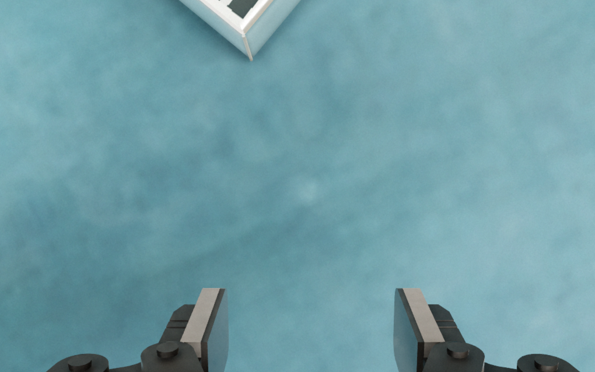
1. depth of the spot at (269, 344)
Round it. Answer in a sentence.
The spot at (269, 344) has a depth from the camera of 33 cm.
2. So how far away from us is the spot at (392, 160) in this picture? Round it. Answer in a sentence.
Along the camera's viewing axis, the spot at (392, 160) is 33 cm out.
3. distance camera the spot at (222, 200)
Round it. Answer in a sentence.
The camera sees the spot at (222, 200) at a depth of 33 cm.
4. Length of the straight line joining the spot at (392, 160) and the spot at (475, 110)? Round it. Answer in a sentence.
The distance of the spot at (392, 160) from the spot at (475, 110) is about 5 cm.
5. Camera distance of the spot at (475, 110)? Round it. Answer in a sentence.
The camera is separated from the spot at (475, 110) by 33 cm.
